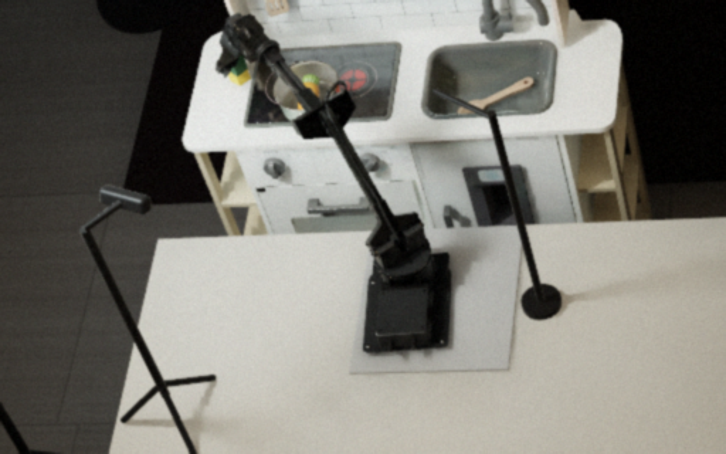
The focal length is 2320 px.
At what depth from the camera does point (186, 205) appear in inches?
194.15

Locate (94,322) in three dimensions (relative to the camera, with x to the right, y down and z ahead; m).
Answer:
(-0.553, 0.197, 4.781)

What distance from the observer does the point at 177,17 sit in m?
5.29

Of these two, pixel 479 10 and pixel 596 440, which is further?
pixel 479 10

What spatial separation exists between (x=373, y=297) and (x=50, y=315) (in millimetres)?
1000

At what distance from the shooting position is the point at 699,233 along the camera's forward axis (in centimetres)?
403.1

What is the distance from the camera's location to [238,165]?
175.68 inches

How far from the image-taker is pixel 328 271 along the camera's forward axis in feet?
13.65

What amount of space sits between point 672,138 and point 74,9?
4.897 ft

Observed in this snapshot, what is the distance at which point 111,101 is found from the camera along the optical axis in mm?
5178

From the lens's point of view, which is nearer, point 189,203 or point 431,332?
point 431,332

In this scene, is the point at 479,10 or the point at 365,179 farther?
the point at 479,10

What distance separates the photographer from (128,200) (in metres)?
3.63

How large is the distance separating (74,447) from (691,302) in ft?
4.38

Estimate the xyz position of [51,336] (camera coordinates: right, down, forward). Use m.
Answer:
(-0.640, 0.226, 4.782)

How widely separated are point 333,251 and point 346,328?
17.9 centimetres

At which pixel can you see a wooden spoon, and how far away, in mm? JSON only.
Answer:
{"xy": [514, 88], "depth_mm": 4241}

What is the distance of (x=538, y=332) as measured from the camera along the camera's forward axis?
3973 millimetres
